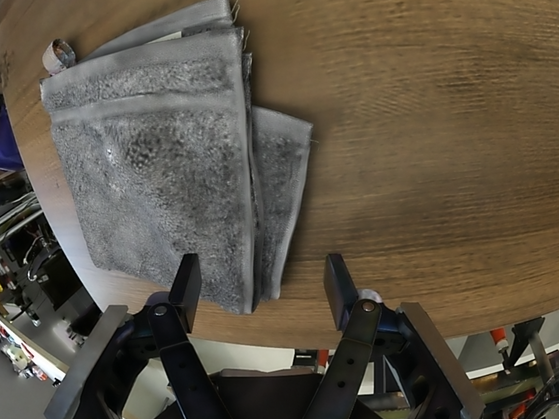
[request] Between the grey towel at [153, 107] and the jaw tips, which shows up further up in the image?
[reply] In the image, the grey towel at [153, 107] appears further up.
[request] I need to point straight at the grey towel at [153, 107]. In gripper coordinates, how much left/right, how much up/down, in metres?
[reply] It's 0.06 metres left and 0.08 metres up in the gripper's frame.
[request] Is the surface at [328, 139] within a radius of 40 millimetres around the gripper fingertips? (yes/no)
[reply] No
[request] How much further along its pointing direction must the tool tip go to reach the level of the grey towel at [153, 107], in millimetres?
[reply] About 19 millimetres.
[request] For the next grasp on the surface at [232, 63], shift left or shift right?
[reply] My answer: left.
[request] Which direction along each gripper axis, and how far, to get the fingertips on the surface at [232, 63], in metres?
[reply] In the gripper's own frame, the offset from the fingertips to the surface at [232, 63] is 0.02 metres left, 0.10 metres up and 0.01 metres forward.
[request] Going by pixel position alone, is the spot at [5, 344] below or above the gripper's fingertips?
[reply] In the frame, the spot at [5, 344] is below the gripper's fingertips.
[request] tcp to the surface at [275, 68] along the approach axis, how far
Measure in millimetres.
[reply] About 25 millimetres, forward only.
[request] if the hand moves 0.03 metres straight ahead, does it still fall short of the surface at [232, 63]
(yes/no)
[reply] No
